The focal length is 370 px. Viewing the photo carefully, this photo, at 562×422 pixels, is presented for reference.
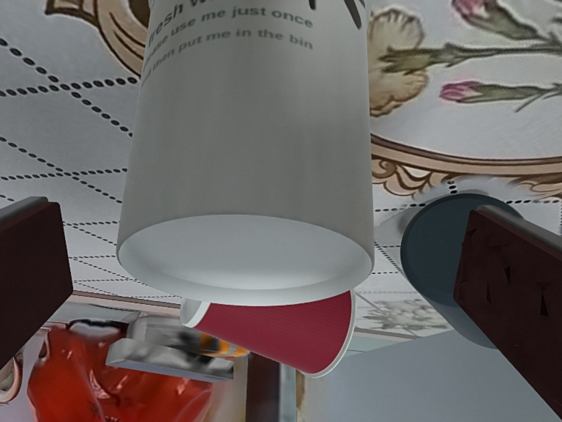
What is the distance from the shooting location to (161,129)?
6.6cm

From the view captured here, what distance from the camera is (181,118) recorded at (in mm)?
64

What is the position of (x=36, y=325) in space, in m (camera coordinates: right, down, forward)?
(-0.045, 0.021, 0.067)

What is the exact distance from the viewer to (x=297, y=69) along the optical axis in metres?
0.069

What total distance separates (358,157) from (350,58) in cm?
2.5

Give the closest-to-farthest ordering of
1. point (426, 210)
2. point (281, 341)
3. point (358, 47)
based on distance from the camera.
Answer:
point (358, 47), point (426, 210), point (281, 341)

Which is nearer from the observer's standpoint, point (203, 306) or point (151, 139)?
point (151, 139)

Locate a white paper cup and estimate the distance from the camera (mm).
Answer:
(277, 121), 63 mm

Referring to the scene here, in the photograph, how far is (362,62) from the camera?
88 millimetres

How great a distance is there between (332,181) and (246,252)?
27 mm

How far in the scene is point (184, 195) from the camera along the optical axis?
2.26 inches

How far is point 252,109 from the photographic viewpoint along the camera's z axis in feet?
0.206

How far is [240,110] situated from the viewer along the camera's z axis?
0.063m

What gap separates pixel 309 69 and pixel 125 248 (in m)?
0.051

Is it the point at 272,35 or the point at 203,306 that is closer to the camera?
the point at 272,35

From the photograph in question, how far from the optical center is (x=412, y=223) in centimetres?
21.9

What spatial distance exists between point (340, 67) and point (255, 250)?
0.137 feet

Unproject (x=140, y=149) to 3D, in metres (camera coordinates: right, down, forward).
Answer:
(-0.027, -0.012, 0.069)
